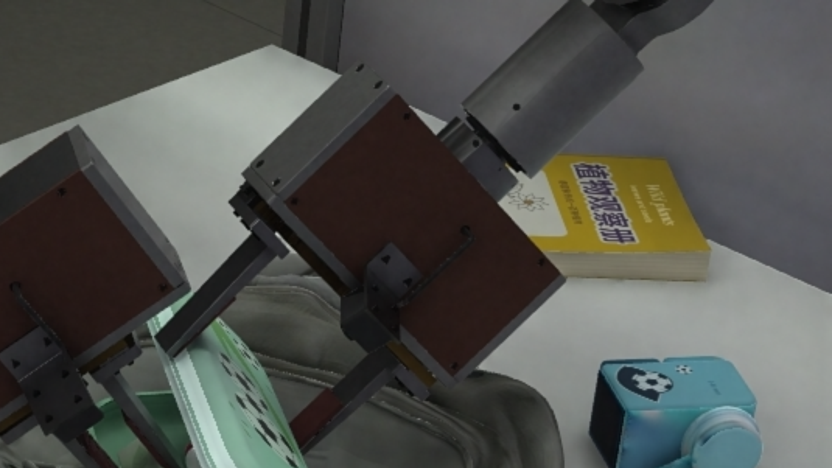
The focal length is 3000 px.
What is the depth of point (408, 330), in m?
1.50
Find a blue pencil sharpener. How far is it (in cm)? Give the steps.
Pixel: (669, 431)
Opposite edges: (592, 438), (760, 431)
Size in pixels = sqrt((760 - 592)**2 + (438 - 431)**2) = 168 px
Physical size ~ 9.5 cm
Depth = focal length * physical size / size in pixels = 3000 * 9.5 / 168 = 169.6 cm
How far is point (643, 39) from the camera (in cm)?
148.8
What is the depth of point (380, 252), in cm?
148.0
